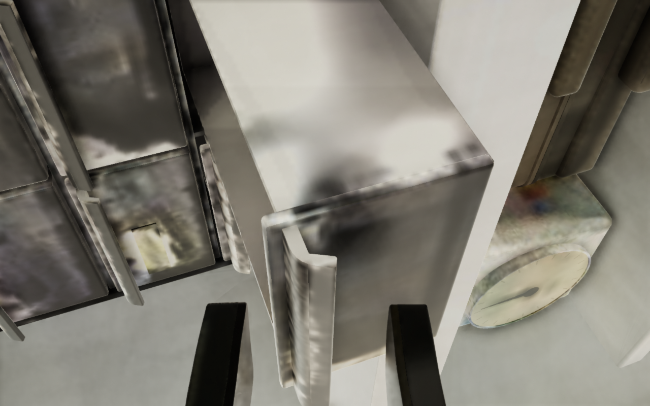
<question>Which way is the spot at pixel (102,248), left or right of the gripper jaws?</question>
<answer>left</answer>
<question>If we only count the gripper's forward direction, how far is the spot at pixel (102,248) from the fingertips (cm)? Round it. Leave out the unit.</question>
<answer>9</answer>
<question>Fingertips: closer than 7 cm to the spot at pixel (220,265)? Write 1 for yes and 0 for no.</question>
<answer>0</answer>
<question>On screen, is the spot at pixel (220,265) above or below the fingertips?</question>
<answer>above</answer>
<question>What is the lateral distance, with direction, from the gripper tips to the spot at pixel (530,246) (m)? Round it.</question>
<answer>right by 0.16</answer>
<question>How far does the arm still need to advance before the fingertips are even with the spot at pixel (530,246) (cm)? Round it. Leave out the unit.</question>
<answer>28</answer>
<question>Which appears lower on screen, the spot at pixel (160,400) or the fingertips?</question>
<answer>the spot at pixel (160,400)</answer>
